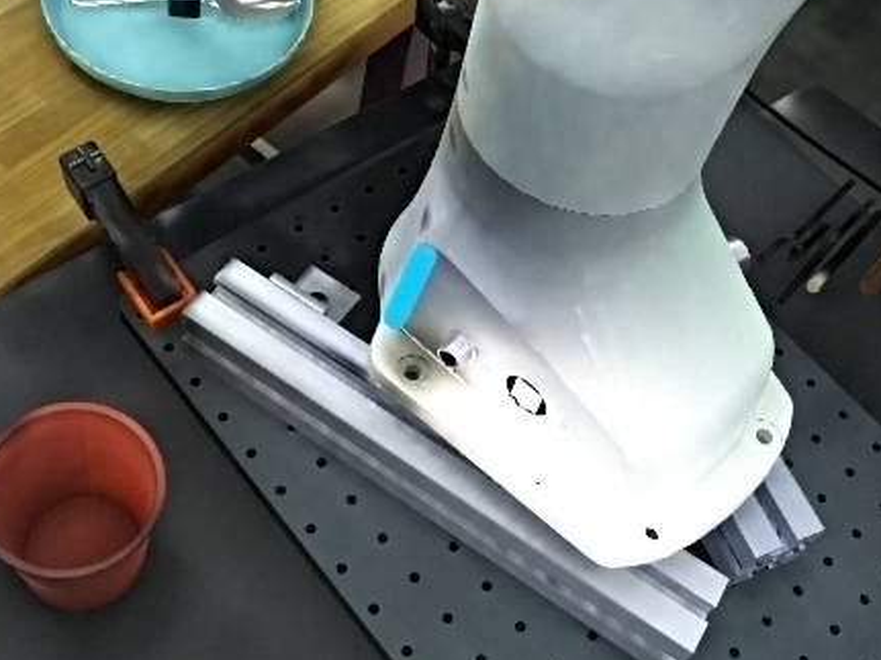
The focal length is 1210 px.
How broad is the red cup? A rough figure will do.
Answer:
8cm
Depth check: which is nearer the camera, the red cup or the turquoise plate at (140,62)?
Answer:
It's the red cup.
